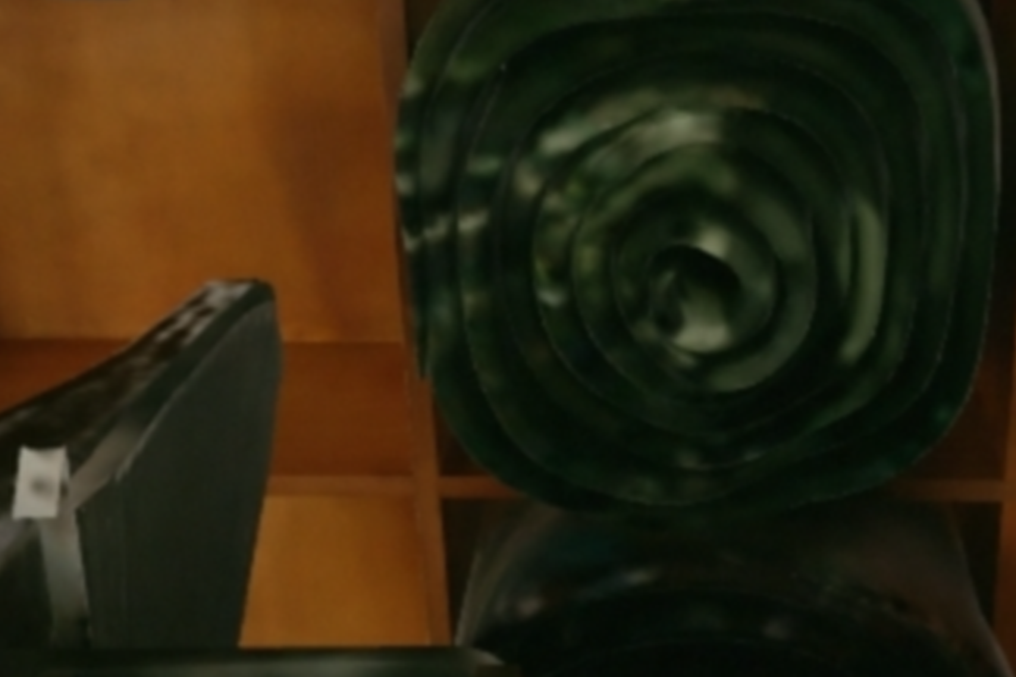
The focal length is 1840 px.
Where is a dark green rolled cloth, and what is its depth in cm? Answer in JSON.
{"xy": [804, 314], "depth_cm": 22.7}
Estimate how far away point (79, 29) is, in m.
0.28
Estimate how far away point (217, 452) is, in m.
0.17
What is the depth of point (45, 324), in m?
0.30
